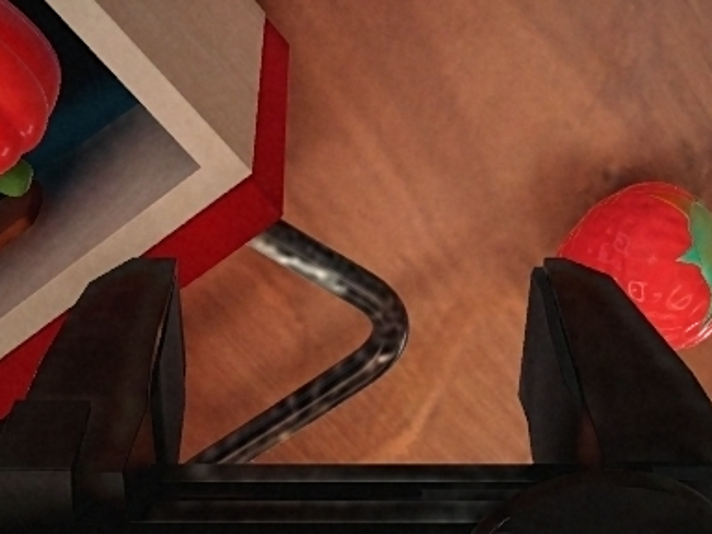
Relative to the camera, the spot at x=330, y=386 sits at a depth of 249 mm.
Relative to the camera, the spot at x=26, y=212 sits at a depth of 220 mm.
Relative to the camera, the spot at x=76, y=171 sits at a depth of 232 mm.
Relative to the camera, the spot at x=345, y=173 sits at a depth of 272 mm.
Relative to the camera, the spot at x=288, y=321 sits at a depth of 293 mm.
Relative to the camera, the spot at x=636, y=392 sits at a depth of 136 mm.
